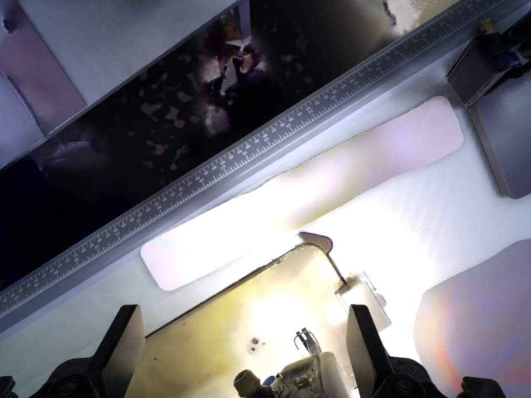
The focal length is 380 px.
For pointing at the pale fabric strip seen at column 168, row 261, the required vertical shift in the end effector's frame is down.
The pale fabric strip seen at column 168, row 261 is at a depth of 15.0 inches.
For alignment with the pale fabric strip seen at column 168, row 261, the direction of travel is left.
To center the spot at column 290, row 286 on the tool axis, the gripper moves 1.3 inches to the right and 4.8 inches down.
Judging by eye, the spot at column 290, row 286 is 15.4 inches from the camera.
